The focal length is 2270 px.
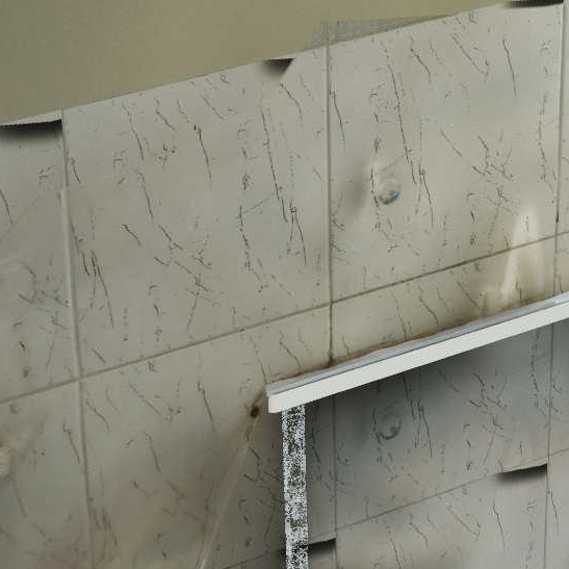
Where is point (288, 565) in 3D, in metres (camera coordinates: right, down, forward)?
(0.008, 0.519, 4.195)

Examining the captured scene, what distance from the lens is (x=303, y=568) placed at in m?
4.217

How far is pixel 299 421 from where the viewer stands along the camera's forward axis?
4.067m

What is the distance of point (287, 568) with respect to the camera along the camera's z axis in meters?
4.197

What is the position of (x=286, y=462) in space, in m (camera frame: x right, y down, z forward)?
(0.004, 0.320, 4.091)

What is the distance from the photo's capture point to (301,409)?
4058 mm

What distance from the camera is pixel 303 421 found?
4.072 m

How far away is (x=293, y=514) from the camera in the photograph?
4151 millimetres

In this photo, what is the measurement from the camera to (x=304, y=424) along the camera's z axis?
4076mm

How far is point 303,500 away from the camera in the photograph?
414.9cm

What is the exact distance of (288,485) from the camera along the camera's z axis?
411.6cm
